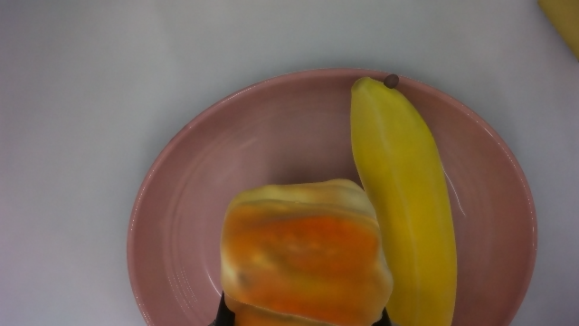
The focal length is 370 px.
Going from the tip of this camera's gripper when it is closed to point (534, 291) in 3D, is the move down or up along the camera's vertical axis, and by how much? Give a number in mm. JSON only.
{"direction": "down", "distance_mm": 23}

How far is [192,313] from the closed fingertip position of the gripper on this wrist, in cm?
8.6

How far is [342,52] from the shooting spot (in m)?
0.171

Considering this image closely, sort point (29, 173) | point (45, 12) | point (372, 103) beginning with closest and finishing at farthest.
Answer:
point (372, 103) < point (45, 12) < point (29, 173)

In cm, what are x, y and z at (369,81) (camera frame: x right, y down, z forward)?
(3.1, -3.1, 14.3)

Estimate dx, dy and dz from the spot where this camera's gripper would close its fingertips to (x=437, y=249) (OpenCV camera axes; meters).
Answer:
(0.060, -0.015, 0.008)

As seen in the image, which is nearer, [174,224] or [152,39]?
[152,39]

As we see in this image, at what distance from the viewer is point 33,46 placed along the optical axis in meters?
0.169

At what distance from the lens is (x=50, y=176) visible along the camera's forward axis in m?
0.191

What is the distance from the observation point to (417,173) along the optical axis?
5.67 inches

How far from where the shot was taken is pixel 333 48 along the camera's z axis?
0.170 meters

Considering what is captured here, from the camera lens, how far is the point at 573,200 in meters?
0.199

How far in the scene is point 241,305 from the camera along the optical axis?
0.414ft

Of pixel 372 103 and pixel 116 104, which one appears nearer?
pixel 372 103

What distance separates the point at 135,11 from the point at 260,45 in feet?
0.188

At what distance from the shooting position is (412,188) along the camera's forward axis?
146mm

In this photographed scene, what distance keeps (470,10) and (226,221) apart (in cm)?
14.2

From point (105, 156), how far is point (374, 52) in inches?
5.63

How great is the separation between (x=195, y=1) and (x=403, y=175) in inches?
4.59

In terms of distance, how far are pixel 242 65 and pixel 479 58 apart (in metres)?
0.111

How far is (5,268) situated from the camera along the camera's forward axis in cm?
21.1

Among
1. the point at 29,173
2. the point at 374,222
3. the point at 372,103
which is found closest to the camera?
the point at 374,222

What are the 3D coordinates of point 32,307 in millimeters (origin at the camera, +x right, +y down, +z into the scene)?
(-155, 87, 220)

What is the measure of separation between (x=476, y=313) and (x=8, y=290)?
0.269 meters

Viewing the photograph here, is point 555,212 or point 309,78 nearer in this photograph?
point 309,78

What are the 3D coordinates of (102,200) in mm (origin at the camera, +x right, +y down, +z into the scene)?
(-100, 20, 196)

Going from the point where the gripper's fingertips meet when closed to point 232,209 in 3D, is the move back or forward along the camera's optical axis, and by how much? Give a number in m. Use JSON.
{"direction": "back", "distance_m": 0.026}
